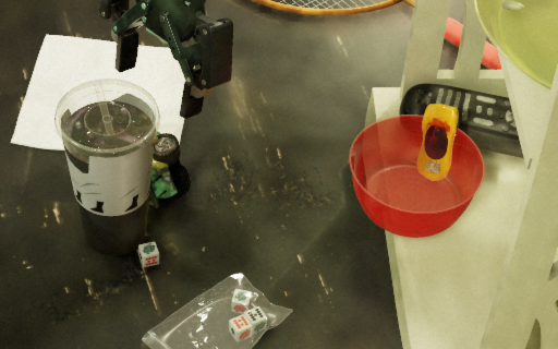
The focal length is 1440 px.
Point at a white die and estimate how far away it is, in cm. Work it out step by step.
Location: (145, 255)
Edge pixels: (146, 243), (151, 265)
Size in the image = sqrt((151 - 146)^2 + (265 - 243)^2) = 23 px
Actual size: about 2.1 cm
Depth = focal length * actual size / size in the image = 1440 * 2.1 / 23 = 131.5 cm
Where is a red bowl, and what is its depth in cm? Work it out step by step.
Location: (435, 205)
Edge pixels: (350, 153), (472, 198)
Size in the image = sqrt((472 - 350)^2 + (198 - 153)^2) = 130 px
Actual size: about 11.7 cm
Depth = focal length * actual size / size in the image = 1440 * 11.7 / 130 = 129.6 cm
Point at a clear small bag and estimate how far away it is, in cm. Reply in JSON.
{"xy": [239, 322], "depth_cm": 127.5}
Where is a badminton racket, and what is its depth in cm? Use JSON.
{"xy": [352, 11], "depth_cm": 158.2}
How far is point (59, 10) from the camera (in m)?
1.574
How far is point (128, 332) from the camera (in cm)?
128.5
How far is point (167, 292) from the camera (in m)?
1.318
